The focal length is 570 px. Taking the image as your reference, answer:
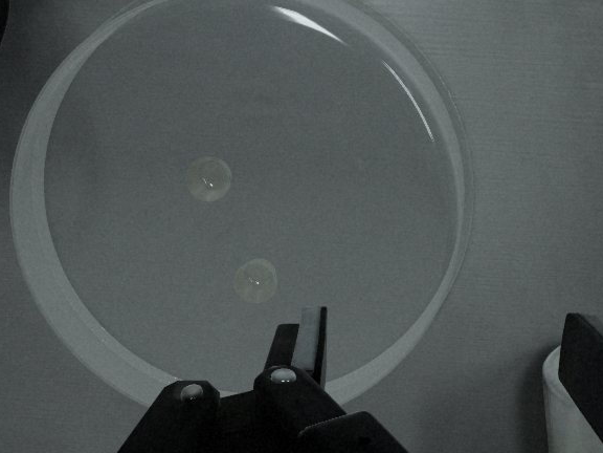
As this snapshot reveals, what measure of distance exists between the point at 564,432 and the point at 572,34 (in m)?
0.212

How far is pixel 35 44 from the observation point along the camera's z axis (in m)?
0.327

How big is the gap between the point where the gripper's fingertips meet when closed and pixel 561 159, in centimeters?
20.4

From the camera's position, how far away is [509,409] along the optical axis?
0.360m

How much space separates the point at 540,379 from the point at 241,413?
0.296 meters

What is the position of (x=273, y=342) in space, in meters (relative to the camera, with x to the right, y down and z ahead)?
(-0.007, 0.029, 0.144)

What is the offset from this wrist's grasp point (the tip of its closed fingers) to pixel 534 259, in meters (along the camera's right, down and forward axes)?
(0.100, -0.010, 0.172)

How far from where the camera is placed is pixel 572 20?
0.305m

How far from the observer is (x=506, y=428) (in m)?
0.363

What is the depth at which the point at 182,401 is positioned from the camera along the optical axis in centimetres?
10.8

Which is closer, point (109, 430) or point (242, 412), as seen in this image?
point (242, 412)

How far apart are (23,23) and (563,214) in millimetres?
326

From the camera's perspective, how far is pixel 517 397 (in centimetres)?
35.8

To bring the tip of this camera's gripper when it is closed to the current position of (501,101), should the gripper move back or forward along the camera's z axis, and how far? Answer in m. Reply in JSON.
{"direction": "forward", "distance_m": 0.152}

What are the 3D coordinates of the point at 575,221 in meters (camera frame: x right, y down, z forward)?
(0.162, -0.003, 0.330)

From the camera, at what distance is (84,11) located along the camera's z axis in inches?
12.64

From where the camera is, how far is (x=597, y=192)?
0.325 m

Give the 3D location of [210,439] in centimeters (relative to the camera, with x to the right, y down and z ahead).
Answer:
(-1.7, 4.0, 10.9)

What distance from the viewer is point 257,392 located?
0.363 ft

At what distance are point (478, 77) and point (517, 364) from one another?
0.178 metres

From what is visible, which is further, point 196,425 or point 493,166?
point 493,166

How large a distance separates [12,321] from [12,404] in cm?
5.8

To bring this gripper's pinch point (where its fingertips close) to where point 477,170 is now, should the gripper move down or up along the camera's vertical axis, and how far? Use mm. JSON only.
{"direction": "up", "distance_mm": 63}

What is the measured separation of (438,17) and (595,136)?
0.113 metres

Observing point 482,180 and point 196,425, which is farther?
point 482,180

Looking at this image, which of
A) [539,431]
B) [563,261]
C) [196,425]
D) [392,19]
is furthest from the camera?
[539,431]

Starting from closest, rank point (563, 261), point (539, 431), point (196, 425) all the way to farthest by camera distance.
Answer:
point (196, 425) < point (563, 261) < point (539, 431)
